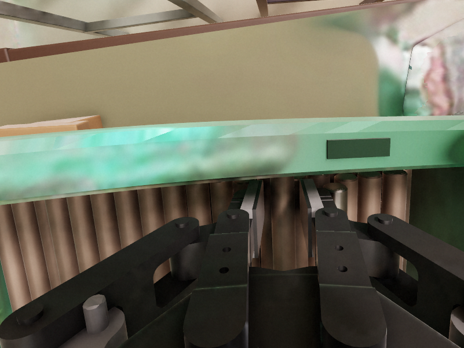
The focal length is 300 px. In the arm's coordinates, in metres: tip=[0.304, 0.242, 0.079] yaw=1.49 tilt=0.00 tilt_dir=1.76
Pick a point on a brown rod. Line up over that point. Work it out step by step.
Brown rod: at (9, 241)
Spot straight below the gripper: (281, 195)
Gap right in the image ≈ -0.161 m
Gap up in the image ≈ -0.027 m
Image right, in the arm's axes = (cos(yaw), sin(yaw)) = (cos(1.49), sin(1.49)) = (0.081, 0.997)
Image up, in the arm's axes = (-sin(yaw), cos(yaw)) = (-0.997, 0.081)
Move = gap right × image right + gap up × image up = -0.161 × (0.081, 0.997) + (-0.027) × (-0.997, 0.081) = (0.014, -0.163) m
New position = tip + move = (0.304, 0.242) + (0.014, -0.163) = (0.318, 0.079) m
Length of the move = √(0.014² + (-0.163)²) = 0.164 m
Lined up to begin with (within 0.02 m)? 0.164 ≥ 0.02, so no
